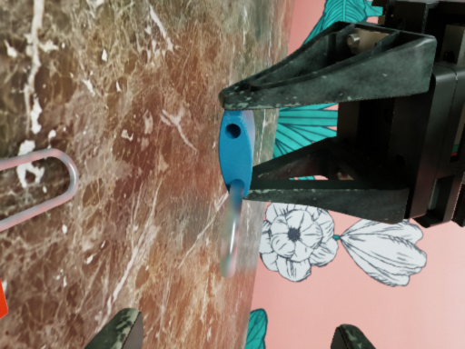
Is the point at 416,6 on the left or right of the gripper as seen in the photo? Right.
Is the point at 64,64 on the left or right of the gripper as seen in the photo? Left.
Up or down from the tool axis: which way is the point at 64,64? Up.
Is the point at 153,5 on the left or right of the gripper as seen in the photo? Left.
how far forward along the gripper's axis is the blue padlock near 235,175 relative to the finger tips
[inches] 2.6 in.
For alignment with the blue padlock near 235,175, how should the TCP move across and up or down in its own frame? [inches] Left by 0.1 in, up by 0.4 in.
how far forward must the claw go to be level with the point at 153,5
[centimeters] 20.9 cm.
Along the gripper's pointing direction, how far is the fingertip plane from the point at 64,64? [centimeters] 11.6 cm.
